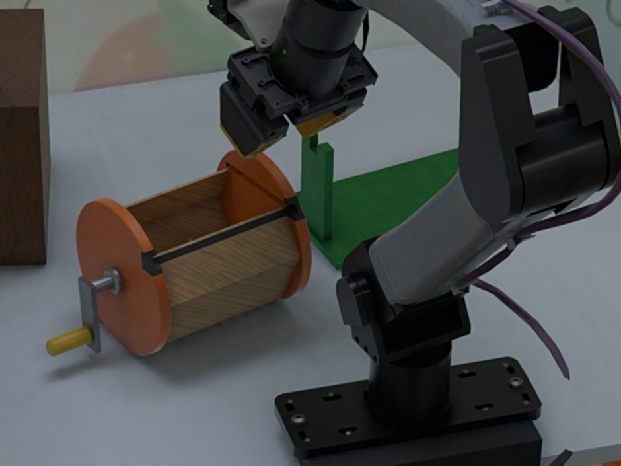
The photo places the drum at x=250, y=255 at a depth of 2.17 metres.
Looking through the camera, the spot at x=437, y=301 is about 2.03 metres away.
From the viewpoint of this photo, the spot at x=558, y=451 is 2.12 metres away.
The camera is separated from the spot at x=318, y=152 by 2.28 metres.
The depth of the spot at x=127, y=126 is 2.47 metres.
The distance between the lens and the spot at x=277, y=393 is 2.17 metres.
